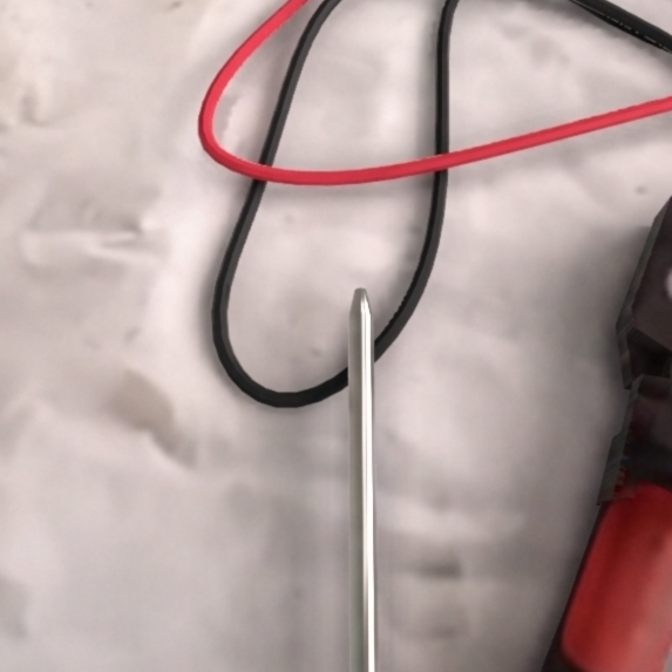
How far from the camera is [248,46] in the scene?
172 mm

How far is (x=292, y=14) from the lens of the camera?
18.2cm

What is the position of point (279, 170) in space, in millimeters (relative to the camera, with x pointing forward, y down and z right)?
(162, -37, -12)

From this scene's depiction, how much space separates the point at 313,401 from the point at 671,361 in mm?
69

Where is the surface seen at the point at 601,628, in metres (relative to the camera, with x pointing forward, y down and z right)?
(0.124, 0.047, 0.043)

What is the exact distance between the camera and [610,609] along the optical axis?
125mm

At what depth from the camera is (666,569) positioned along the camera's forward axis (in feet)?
0.42

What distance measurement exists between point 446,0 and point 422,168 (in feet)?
0.17

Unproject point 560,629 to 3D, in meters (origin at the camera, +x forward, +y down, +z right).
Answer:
(0.129, 0.049, 0.038)

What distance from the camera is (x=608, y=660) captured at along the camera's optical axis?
12.2 cm

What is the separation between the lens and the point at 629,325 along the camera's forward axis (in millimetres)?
145

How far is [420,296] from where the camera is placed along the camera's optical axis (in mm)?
155

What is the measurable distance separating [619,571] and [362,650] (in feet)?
0.15

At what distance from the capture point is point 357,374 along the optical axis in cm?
14.2

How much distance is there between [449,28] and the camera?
0.588 ft
